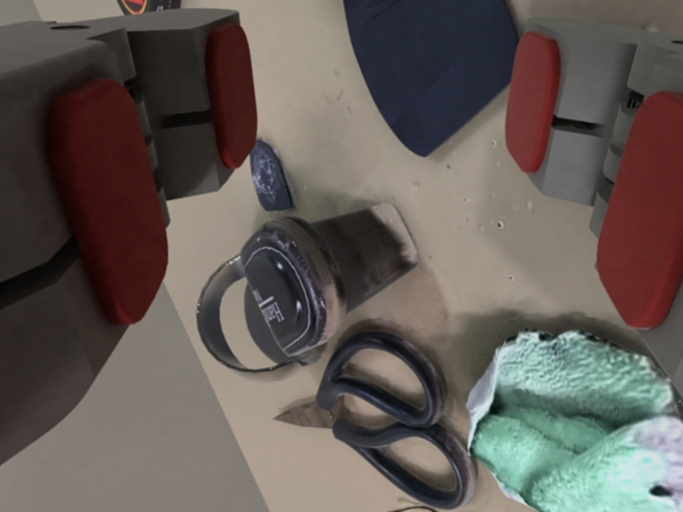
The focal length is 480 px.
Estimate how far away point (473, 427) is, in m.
0.203
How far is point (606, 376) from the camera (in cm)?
15.8
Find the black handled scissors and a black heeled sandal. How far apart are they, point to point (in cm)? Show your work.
Black handled scissors: pixel (319, 413), depth ≈ 34.8 cm
Black heeled sandal: pixel (323, 263), depth ≈ 18.6 cm
Offset across the image ≈ 11.6 cm
Depth offset = 34.8 - 18.6 = 16.2 cm
Total distance = √(offset across the image² + depth offset²) = √(11.6² + 16.2²) = 19.9 cm
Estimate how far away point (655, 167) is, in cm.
6.3
